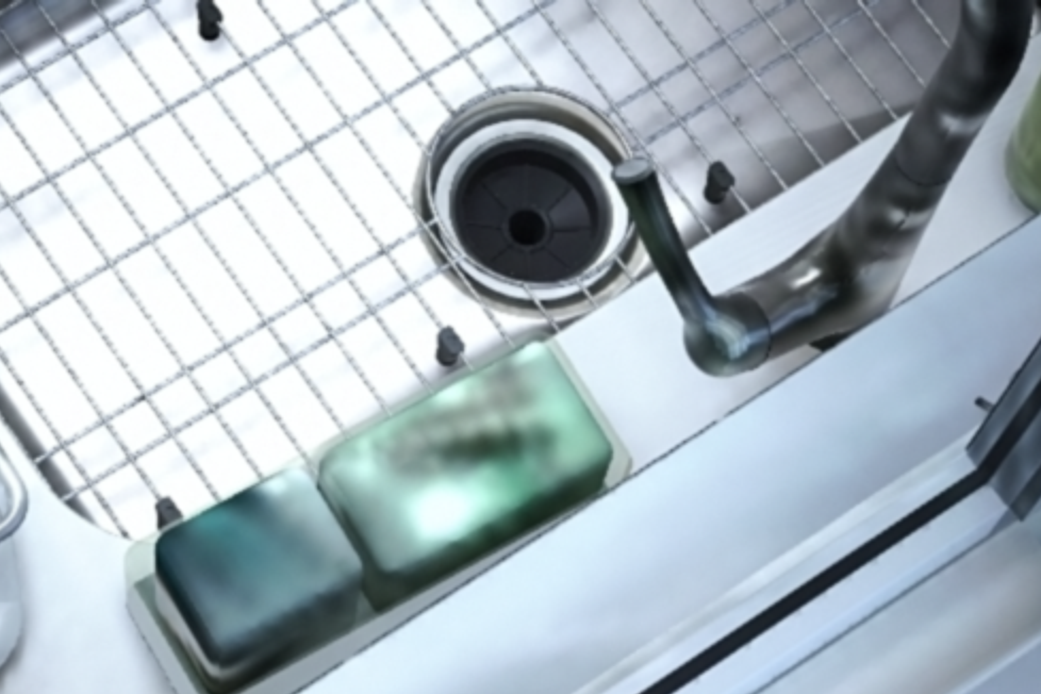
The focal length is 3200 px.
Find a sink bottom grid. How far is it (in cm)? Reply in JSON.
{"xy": [714, 190], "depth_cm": 175.0}
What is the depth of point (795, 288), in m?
1.402
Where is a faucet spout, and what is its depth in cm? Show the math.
Position in the image: (995, 30)
Edge pixels: (934, 73), (997, 102)
Span in pixels = sqrt((997 - 934)**2 + (102 - 73)**2) = 69 px
Actual span ~ 2.7 cm
Depth = focal length * actual span / span in pixels = 3200 * 2.7 / 69 = 125.2 cm
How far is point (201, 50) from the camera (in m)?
1.773
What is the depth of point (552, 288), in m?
1.720
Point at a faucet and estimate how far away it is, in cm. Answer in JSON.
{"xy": [820, 284], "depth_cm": 140.3}
